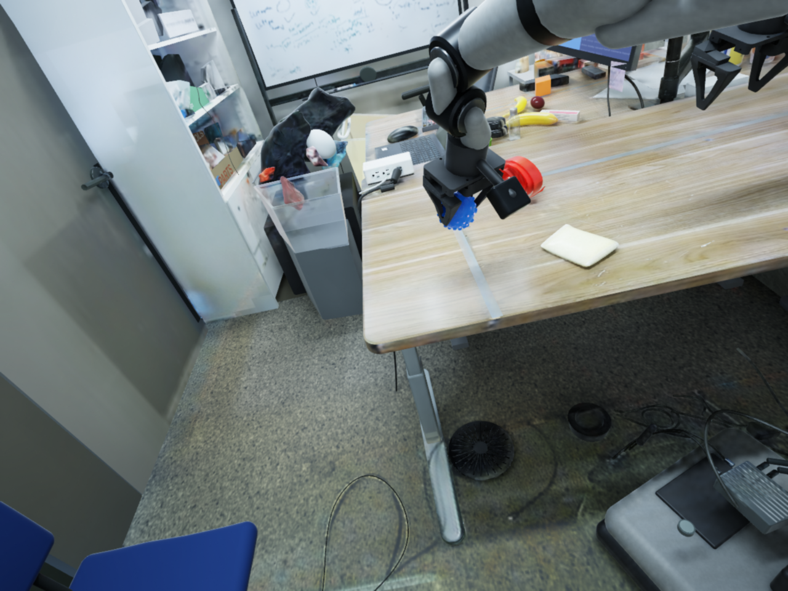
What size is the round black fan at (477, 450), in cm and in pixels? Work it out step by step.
Real size ≈ 21.6 cm
Edges: (448, 450), (514, 450)
Size in pixels = 514 - 448 = 66 px
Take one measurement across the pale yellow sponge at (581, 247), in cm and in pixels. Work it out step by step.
Real size ≈ 10.8 cm
Edges: (550, 236), (606, 256)
Size in pixels = √((606 - 550)² + (256 - 236)²) = 59 px
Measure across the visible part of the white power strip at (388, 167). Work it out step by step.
Real size ≈ 13.9 cm
Edges: (364, 174), (412, 162)
Size in pixels = √((412 - 364)² + (174 - 162)²) = 49 px
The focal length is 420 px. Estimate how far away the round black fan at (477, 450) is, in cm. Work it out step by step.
Depth = focal length · real size / size in pixels = 420 · 21.6 / 66 = 137.5 cm
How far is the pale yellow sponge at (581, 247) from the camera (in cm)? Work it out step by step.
Depth = focal length · real size / size in pixels = 420 · 10.8 / 59 = 76.9 cm
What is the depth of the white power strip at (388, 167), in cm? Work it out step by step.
Depth = focal length · real size / size in pixels = 420 · 13.9 / 49 = 119.1 cm
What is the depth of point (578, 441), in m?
1.390
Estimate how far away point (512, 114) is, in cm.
129.0
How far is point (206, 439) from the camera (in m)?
1.747
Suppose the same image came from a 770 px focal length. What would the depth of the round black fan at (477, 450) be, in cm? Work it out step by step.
Depth = focal length · real size / size in pixels = 770 · 21.6 / 66 = 252.0 cm
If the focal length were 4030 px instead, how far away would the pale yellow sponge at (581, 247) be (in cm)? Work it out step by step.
Depth = focal length · real size / size in pixels = 4030 · 10.8 / 59 = 737.7 cm
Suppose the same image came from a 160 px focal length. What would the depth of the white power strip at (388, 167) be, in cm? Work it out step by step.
Depth = focal length · real size / size in pixels = 160 · 13.9 / 49 = 45.4 cm
